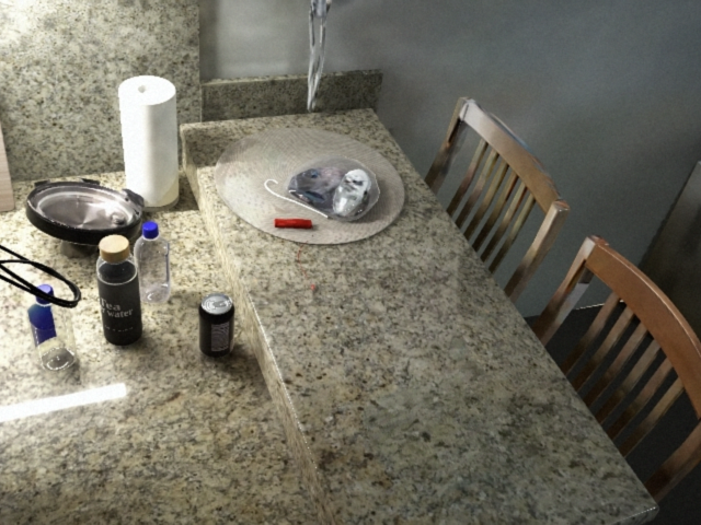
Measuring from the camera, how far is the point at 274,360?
135.4 centimetres

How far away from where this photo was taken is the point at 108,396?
1398mm

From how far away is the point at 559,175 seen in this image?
2.486 metres

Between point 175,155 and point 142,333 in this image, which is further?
point 175,155

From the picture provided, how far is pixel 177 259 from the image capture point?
168.1 centimetres

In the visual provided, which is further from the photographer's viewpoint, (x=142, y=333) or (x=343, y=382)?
(x=142, y=333)

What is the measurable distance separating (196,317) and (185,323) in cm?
2.6

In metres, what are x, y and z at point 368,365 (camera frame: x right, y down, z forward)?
(0.032, 0.182, 1.369)

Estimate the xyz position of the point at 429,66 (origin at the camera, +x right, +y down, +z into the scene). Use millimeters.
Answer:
(206, -510, 2020)

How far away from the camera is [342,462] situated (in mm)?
1216

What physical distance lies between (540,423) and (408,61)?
1.047 metres

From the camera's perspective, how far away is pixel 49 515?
48.00 inches

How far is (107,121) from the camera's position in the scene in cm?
178.6

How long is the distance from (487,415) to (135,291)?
66.1 centimetres

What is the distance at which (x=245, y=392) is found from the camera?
1440mm

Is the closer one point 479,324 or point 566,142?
point 479,324

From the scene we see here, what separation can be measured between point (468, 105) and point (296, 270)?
0.697 meters
